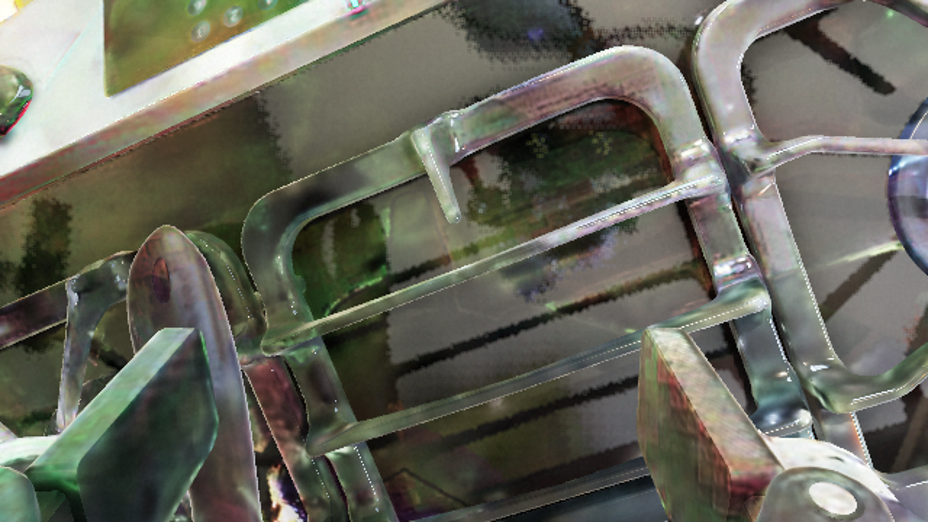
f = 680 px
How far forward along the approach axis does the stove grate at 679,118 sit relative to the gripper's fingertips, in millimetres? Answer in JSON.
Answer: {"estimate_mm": 173}
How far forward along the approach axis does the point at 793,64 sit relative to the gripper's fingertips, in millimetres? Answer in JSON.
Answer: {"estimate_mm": 198}
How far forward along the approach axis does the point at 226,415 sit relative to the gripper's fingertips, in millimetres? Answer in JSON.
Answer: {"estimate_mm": 98}
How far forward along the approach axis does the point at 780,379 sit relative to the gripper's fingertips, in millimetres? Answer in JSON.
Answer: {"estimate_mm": 143}
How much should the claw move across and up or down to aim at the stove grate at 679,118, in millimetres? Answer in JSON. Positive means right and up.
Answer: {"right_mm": 94, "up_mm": 14}
